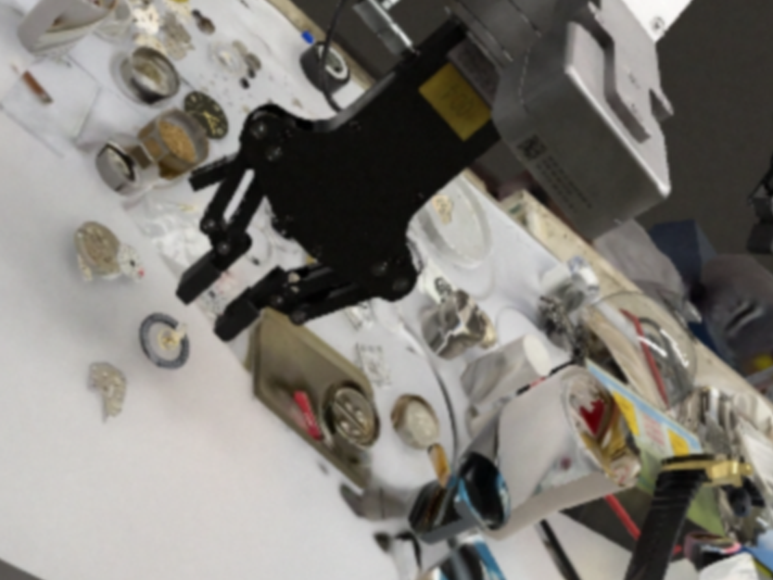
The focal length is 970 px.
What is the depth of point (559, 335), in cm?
67.2
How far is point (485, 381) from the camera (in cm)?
55.6
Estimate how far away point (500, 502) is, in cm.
47.2
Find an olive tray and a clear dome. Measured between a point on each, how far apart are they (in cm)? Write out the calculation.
Olive tray: pixel (348, 415), depth ~ 46.4 cm
Clear dome: pixel (669, 352), depth ~ 66.2 cm
Gap across the image ~ 21.8 cm
Depth gap = 66.2 - 46.4 = 19.8 cm
Distance = sqrt(gap across the image**2 + depth gap**2) = sqrt(21.8**2 + 19.8**2) = 29.4 cm
